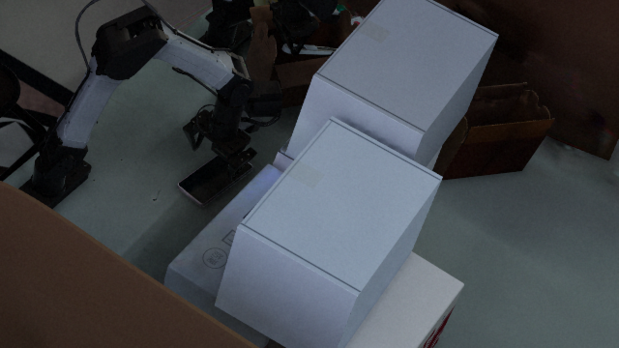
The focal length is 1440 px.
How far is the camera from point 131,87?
3.112 meters

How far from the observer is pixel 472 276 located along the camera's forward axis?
2958 millimetres

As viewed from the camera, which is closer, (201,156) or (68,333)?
(68,333)

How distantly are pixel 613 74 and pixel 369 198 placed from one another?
838 millimetres

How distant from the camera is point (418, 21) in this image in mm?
2784

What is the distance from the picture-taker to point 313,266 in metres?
2.353

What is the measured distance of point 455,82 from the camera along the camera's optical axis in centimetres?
268.6

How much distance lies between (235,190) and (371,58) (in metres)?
0.470

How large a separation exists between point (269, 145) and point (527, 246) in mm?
588

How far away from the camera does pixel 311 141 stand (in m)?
2.548

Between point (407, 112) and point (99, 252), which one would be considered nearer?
point (99, 252)

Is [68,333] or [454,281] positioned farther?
[454,281]

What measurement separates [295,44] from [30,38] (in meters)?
1.064

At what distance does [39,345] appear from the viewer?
2.334 m

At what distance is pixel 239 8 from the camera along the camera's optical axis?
10.238 feet

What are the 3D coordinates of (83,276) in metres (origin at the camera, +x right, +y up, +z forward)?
(-0.337, -0.154, 2.152)

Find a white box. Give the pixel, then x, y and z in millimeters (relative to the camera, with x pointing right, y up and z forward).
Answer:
[302,265], at (-12, -149, 2352)

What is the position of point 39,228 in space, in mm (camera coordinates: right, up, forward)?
(-402, -81, 2147)
